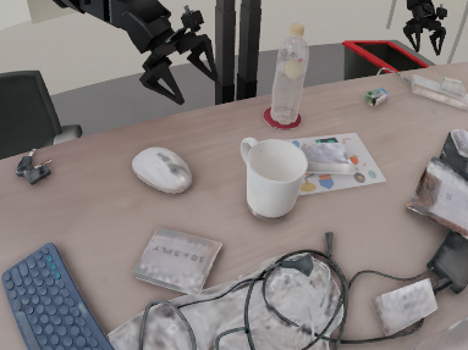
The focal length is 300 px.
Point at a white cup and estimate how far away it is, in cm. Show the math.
Pixel: (275, 167)
Edge pixels: (274, 139), (274, 220)
Apparent size = 220 - 139 = 81 px
Actual size: about 13.0 cm
Distance from the camera = focal length * actual size / apparent size = 300 * 13.0 / 81 = 48.1 cm
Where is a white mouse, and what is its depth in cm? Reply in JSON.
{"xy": [170, 177], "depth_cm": 49.8}
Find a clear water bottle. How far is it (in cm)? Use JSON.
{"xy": [290, 95], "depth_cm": 59.1}
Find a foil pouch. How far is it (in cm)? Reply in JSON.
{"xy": [441, 181], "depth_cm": 50.7}
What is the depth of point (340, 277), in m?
0.39
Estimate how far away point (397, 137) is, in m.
0.63
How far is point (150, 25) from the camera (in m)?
0.47
